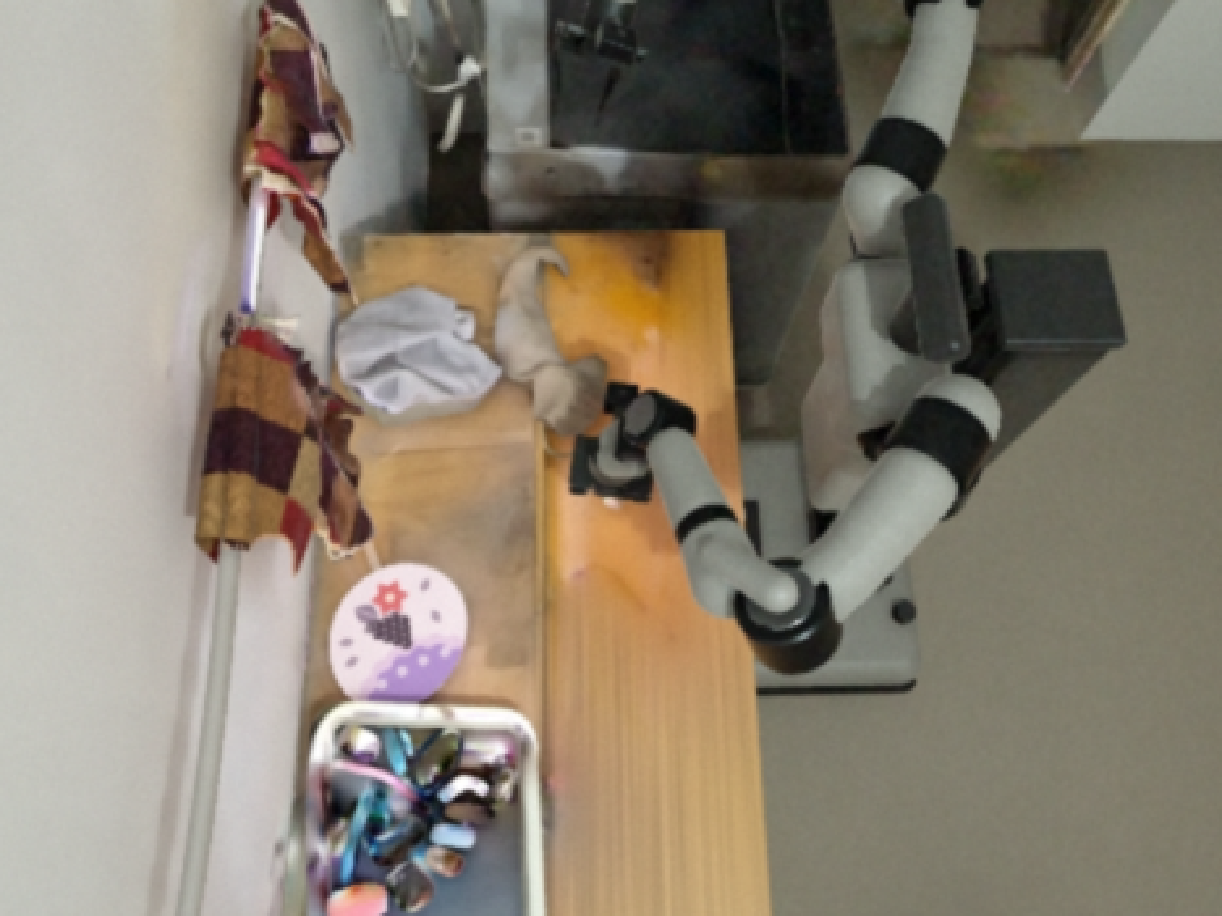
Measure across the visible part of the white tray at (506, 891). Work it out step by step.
Physical size ≈ 26.2 cm
Edges: (306, 853), (541, 853)
Size in the image = 541 - 306 = 235 px
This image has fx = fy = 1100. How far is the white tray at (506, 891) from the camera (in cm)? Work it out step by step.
Distance from the camera = focal length · physical size / size in the image = 1100 · 26.2 / 235 = 122.6 cm
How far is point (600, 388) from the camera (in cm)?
150.8
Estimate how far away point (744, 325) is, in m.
2.11
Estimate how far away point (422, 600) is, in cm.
139.0
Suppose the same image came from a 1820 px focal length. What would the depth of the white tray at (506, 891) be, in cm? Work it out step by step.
Distance from the camera = focal length · physical size / size in the image = 1820 · 26.2 / 235 = 202.9 cm
